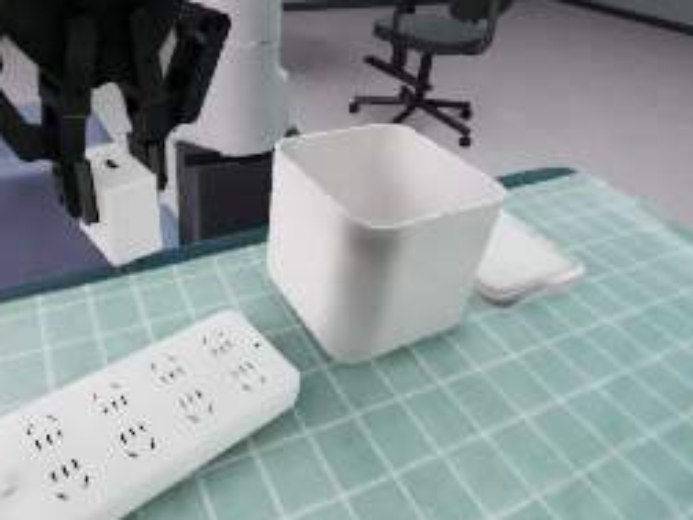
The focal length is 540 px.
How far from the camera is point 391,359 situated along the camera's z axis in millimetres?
457

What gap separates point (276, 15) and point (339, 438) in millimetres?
484

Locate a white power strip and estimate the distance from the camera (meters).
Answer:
(94, 452), 0.322 meters

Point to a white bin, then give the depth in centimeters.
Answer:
[380, 232], 36.4 centimeters

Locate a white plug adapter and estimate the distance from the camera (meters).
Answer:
(127,235), 0.267 meters

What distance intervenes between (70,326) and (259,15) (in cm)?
40.1

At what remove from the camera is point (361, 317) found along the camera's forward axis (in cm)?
41.3

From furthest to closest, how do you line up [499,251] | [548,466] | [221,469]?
[499,251]
[548,466]
[221,469]

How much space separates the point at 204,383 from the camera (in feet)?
1.228

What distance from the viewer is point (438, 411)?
42.4cm

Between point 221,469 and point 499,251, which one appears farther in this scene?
point 499,251

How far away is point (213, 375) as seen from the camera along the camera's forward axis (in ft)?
1.250

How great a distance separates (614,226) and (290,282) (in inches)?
16.47

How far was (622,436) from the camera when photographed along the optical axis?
435 millimetres

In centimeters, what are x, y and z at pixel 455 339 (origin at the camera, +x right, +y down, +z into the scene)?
(8.5, 6.3, 48.7)

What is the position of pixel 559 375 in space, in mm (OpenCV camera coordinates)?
(164, 88, 473)

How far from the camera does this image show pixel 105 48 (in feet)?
0.722

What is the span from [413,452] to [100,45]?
32.0 cm

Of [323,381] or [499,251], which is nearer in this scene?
[323,381]

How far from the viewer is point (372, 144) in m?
0.511
